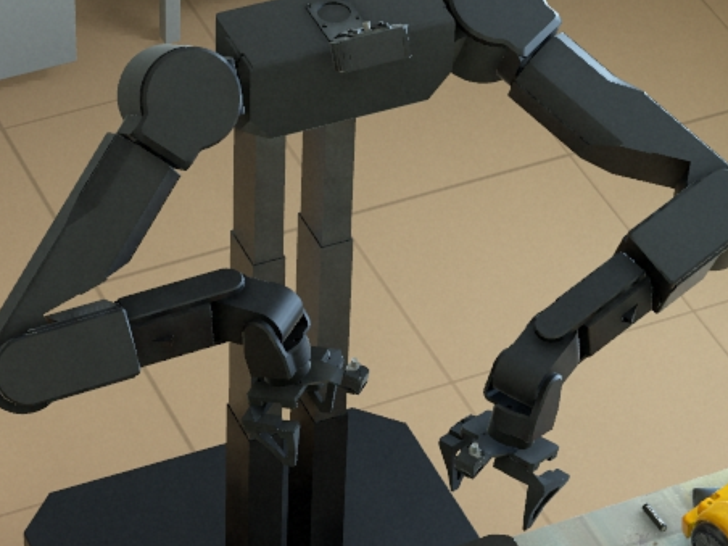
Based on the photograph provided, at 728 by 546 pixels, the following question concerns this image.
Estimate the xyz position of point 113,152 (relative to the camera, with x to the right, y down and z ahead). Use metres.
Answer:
(-0.287, -0.139, 3.663)

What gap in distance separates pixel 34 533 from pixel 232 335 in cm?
96.2

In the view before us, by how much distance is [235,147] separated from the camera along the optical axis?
4.00 metres

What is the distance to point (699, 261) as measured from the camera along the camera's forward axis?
145.67 inches

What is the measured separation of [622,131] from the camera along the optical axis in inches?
148.35

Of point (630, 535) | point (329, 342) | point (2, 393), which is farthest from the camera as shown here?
point (329, 342)

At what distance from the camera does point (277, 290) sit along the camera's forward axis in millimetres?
3722

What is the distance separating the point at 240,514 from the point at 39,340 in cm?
81.9

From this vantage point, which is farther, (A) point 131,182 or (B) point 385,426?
(B) point 385,426

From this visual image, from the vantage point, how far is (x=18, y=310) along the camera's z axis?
3626 mm

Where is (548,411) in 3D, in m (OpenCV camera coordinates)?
(0.212, 0.159, 3.677)

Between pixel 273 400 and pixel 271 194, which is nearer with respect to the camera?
pixel 273 400

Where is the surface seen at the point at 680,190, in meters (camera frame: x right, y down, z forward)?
(0.376, -0.098, 3.794)

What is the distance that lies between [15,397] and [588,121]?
2.461 feet

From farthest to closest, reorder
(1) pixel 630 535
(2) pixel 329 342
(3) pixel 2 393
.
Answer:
(2) pixel 329 342 → (1) pixel 630 535 → (3) pixel 2 393

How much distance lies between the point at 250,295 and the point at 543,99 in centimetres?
42.2

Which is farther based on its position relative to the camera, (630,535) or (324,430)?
(324,430)

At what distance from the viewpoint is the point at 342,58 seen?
3.63 metres

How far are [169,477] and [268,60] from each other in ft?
3.81

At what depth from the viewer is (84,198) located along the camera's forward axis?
11.997 ft

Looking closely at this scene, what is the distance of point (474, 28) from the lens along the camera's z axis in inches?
148.27

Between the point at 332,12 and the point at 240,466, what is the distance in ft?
2.66

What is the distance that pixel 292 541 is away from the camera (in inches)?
177.35
